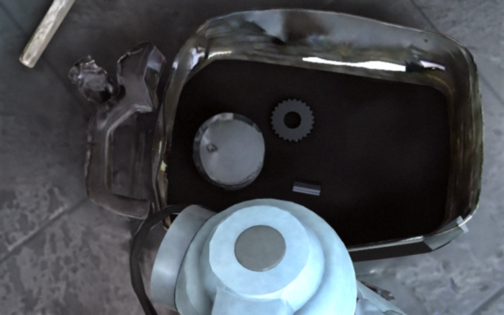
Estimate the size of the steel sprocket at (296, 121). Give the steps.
Actual span ≈ 3.7 cm
Opposite edges: (271, 121), (313, 121)
Span in the image = 313 - 271 = 42 px
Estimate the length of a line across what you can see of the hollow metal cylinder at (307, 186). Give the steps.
Actual span ≈ 2.5 cm
Opposite edges: (293, 184), (320, 188)
Span in the image = √((320 - 293)² + (188 - 184)²) = 27 px
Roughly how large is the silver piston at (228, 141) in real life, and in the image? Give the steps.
Actual span ≈ 6.9 cm
Opposite edges: (228, 112), (228, 190)
Span in the image = 190 - 112 = 78 px
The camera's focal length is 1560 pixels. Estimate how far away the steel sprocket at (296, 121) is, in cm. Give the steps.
Depth = focal length · actual span / span in the image = 1560 · 3.7 / 42 = 137.4 cm
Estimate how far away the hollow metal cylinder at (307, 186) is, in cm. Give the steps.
Depth = focal length · actual span / span in the image = 1560 · 2.5 / 27 = 144.4 cm
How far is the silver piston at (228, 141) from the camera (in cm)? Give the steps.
Depth = focal length · actual span / span in the image = 1560 · 6.9 / 78 = 138.0 cm
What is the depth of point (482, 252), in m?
1.391
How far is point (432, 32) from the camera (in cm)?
131.1
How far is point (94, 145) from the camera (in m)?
1.318
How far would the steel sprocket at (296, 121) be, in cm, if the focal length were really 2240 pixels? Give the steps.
Depth = focal length · actual span / span in the image = 2240 · 3.7 / 42 = 197.3 cm
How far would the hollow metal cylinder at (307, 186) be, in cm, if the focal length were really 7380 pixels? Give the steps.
Depth = focal length · actual span / span in the image = 7380 · 2.5 / 27 = 683.3 cm
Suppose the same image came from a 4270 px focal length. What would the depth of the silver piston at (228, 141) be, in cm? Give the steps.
Depth = focal length · actual span / span in the image = 4270 · 6.9 / 78 = 377.7 cm
